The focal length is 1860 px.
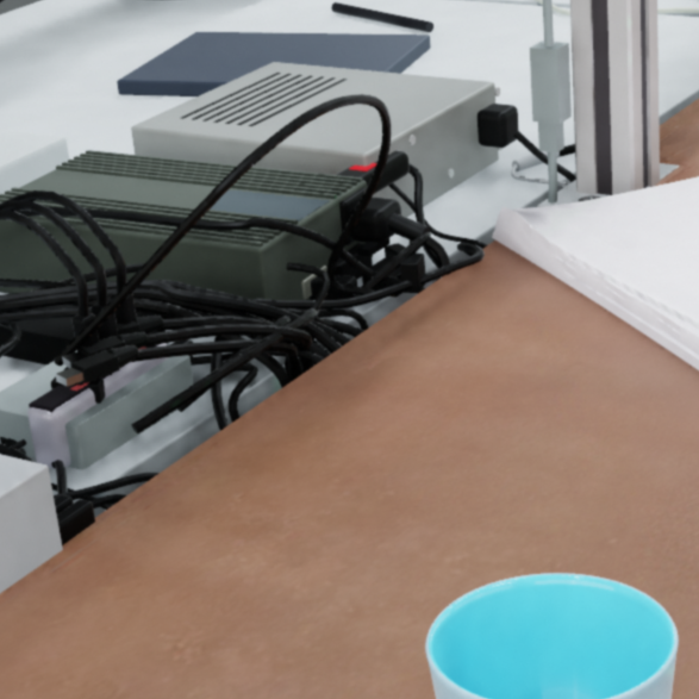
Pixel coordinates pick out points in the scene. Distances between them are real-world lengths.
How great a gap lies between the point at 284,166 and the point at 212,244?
0.15m

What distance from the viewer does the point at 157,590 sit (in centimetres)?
75.4

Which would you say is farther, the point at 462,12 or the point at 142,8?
the point at 142,8

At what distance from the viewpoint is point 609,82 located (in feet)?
3.66

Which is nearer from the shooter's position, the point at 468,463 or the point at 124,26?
the point at 468,463

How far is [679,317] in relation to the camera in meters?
0.94

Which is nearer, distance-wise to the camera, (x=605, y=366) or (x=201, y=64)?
(x=605, y=366)

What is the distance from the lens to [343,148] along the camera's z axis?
3.671ft

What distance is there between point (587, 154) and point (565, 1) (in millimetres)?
536

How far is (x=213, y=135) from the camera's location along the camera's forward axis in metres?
1.17

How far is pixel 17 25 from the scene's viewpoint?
1722 mm

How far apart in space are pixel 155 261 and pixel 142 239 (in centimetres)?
17.3

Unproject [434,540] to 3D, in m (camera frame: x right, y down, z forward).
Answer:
(0.035, 0.079, 0.771)

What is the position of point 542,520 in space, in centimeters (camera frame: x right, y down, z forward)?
(8.1, 7.2, 77.8)

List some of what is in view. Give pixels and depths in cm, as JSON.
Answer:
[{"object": "black cable", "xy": [325, 107], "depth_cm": 87.3}]

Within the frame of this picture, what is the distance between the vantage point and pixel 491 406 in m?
0.89

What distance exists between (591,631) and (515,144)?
0.73 meters

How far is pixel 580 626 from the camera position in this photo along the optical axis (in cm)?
58.4
